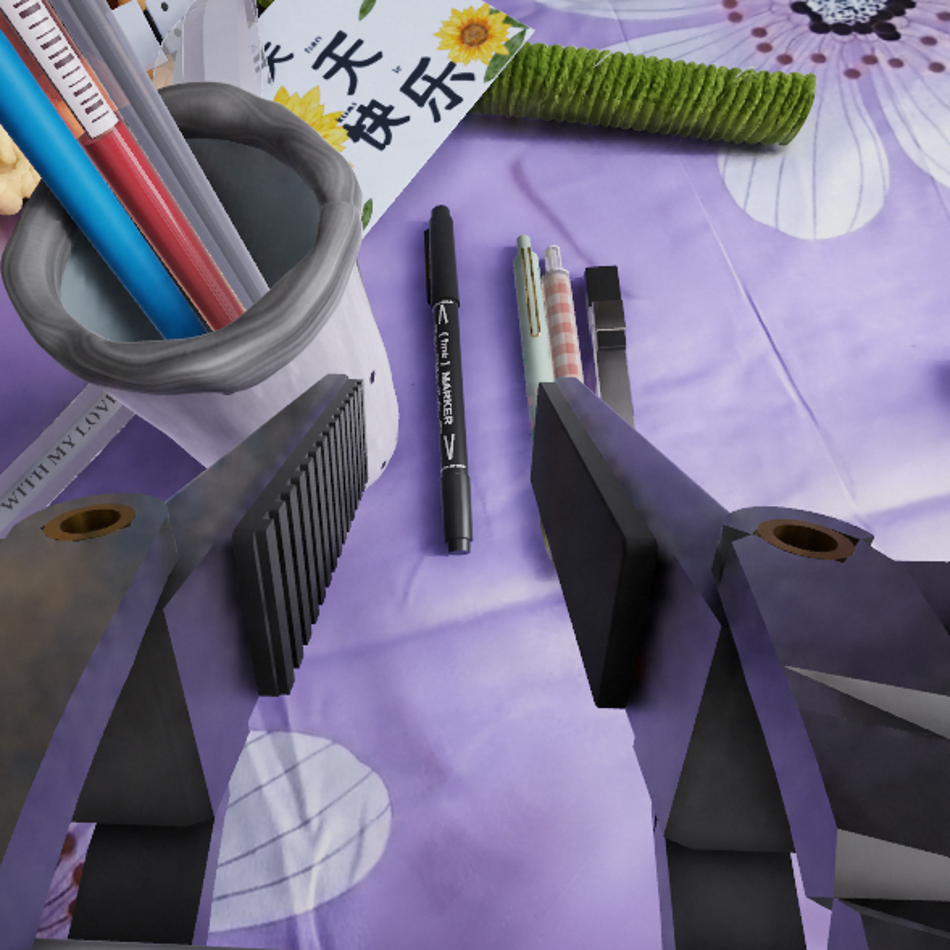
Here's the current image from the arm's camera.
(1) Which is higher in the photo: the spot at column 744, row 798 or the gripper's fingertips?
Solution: The gripper's fingertips
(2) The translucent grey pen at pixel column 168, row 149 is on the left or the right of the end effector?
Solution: Left
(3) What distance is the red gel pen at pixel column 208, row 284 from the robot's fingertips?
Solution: 0.078 m
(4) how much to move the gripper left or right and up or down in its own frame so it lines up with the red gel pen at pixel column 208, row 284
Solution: 0.061 m left, then 0.023 m up
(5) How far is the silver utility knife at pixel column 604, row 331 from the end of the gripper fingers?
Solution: 0.121 m
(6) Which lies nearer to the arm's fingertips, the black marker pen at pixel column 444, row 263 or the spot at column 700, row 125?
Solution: The black marker pen at pixel column 444, row 263
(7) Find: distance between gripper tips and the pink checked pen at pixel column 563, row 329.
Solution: 0.113 m
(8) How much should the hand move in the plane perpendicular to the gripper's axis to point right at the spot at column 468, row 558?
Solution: 0.006 m right, then 0.063 m down
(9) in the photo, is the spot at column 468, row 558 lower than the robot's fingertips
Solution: Yes
